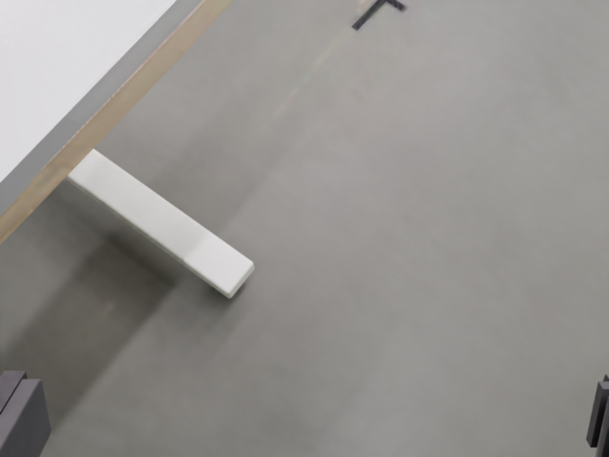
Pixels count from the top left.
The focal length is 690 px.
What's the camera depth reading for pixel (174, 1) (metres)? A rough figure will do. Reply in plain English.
0.42 m or so.
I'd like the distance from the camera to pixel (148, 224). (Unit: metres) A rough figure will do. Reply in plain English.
Its depth is about 0.99 m.
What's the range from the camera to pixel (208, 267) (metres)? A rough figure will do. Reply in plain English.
Around 0.96 m.
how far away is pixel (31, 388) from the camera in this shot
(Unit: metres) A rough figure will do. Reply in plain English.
Somewhere near 0.11 m.
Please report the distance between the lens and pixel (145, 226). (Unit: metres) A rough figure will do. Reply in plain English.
Depth: 0.99 m.
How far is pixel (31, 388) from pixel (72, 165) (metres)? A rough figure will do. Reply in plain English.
Somewhere around 0.33 m.
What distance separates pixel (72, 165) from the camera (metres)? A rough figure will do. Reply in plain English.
Maybe 0.42 m.
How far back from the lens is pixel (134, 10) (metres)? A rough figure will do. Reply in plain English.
About 0.42 m from the camera.
